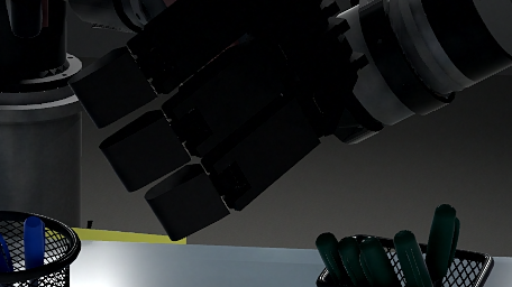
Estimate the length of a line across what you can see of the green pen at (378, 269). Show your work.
Real size ≈ 1.4 cm
Endpoints: (366, 276), (391, 263)
Apparent size = √((391 - 366)² + (276 - 263)²) = 28 px
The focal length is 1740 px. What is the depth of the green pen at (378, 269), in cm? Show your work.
Distance = focal length · real size / apparent size = 1740 · 1.4 / 28 = 87.0 cm
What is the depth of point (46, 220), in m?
0.96
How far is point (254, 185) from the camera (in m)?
0.84
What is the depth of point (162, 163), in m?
0.82
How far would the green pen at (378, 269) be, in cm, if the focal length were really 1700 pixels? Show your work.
Distance = focal length · real size / apparent size = 1700 · 1.4 / 28 = 85.0 cm
